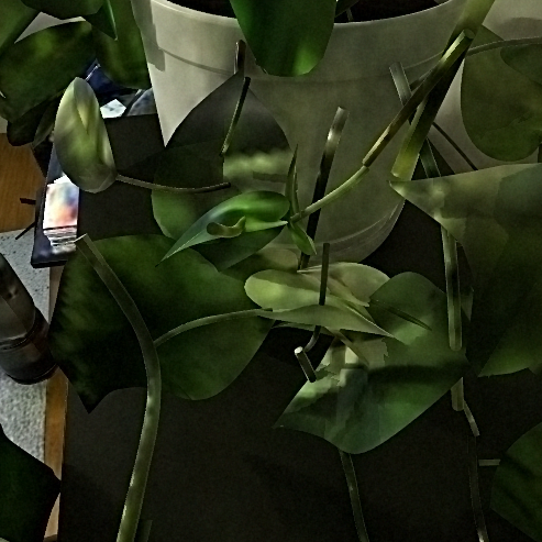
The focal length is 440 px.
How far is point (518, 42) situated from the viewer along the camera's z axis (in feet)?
0.59

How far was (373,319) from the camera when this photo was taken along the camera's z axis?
0.752ft

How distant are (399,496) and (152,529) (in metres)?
0.15

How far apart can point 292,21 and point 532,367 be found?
194mm

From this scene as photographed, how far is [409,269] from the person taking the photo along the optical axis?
0.38 metres

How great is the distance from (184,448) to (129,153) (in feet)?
1.03

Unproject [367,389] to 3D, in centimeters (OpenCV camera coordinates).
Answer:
(4.5, 5.5, 20.6)

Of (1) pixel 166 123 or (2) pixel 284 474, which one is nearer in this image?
(2) pixel 284 474

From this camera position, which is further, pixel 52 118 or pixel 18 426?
pixel 18 426

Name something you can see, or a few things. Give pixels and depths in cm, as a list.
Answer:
- potted trailing plant [277, 44]: 14.3 cm

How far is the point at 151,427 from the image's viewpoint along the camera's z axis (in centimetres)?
17.8

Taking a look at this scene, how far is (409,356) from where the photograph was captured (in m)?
0.20

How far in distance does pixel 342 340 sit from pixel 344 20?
20.4 centimetres

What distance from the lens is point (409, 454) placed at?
29.1cm

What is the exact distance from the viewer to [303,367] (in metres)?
0.23

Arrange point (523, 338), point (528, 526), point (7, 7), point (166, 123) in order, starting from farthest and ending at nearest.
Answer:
1. point (7, 7)
2. point (166, 123)
3. point (528, 526)
4. point (523, 338)

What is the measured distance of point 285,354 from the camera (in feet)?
1.09

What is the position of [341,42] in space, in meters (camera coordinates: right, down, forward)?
(0.034, -0.110, 0.205)
